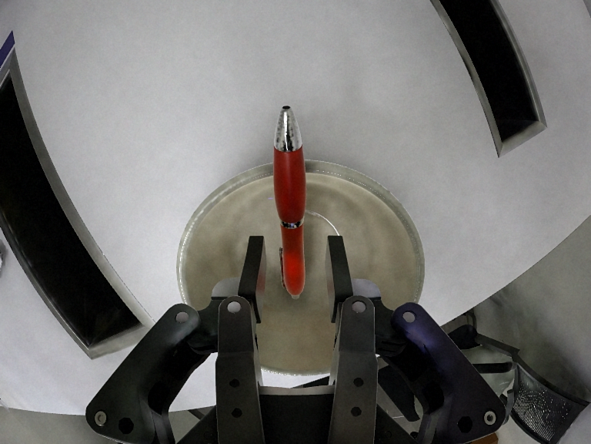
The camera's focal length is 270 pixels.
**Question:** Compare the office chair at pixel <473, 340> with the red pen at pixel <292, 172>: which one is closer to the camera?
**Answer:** the red pen

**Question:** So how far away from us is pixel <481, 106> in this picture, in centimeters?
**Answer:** 15.3 centimeters

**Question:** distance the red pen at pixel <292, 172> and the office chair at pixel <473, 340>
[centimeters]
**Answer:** 91.2 centimeters

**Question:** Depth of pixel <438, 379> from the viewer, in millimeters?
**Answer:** 70 millimeters

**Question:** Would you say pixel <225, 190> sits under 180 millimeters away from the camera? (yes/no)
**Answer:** yes

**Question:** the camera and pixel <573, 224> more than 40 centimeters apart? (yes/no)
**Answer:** no

